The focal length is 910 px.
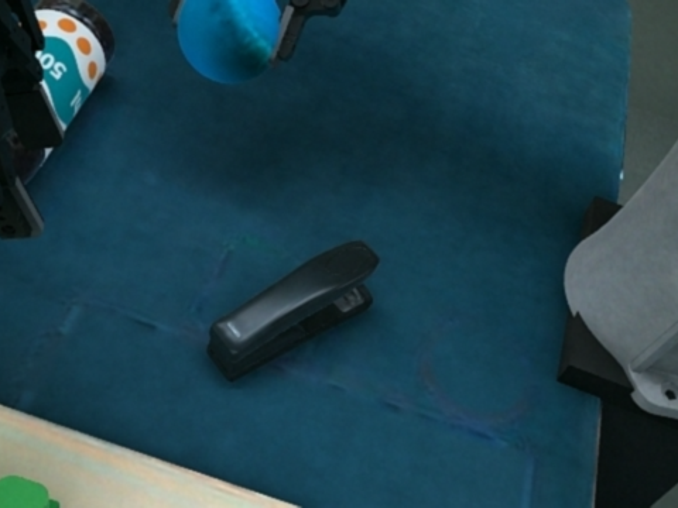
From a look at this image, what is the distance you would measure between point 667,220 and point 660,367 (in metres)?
0.106

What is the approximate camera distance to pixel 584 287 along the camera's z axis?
0.631 m

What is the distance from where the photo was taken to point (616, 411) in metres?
0.645

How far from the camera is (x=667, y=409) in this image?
23.40 inches

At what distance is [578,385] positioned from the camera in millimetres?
614

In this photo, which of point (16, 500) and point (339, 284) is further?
point (339, 284)

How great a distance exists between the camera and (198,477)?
510mm

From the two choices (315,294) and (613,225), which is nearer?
(315,294)

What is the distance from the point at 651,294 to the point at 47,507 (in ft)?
1.245

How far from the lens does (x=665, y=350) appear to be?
1.909 ft

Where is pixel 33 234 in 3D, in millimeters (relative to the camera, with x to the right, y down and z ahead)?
(-150, -9, 447)

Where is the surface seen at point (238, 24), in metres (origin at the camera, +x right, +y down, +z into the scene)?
(-0.061, -0.140, 0.554)

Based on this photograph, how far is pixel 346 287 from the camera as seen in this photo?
56.5 centimetres

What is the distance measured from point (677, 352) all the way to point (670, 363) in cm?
1.3

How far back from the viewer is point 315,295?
555 millimetres

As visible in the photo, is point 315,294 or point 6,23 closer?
point 6,23

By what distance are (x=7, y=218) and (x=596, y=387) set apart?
39.0cm
